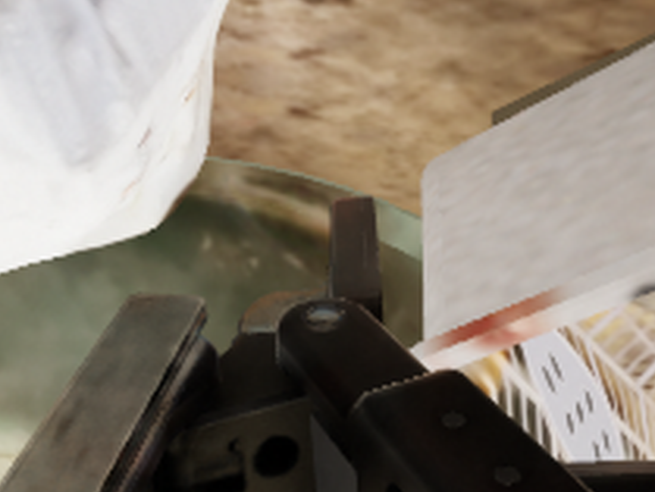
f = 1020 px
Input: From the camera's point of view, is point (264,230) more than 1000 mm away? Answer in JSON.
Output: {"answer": false}
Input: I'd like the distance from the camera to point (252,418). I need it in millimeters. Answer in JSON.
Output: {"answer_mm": 117}
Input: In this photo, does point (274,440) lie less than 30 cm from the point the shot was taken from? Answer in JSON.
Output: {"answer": true}
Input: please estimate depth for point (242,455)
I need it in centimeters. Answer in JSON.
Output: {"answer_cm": 11.9}
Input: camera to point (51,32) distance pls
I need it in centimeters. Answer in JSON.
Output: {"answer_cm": 36.7}
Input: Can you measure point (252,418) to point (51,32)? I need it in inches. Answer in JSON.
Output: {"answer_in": 11.2}
